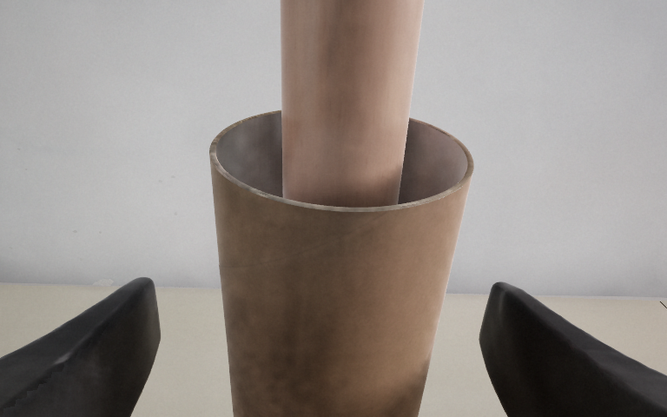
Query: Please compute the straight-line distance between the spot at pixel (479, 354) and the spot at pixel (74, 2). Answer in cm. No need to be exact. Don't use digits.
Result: Forty-three centimetres.
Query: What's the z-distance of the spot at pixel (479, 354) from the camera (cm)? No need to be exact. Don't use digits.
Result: Thirty-nine centimetres.
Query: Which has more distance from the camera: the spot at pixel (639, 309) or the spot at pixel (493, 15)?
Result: The spot at pixel (639, 309).
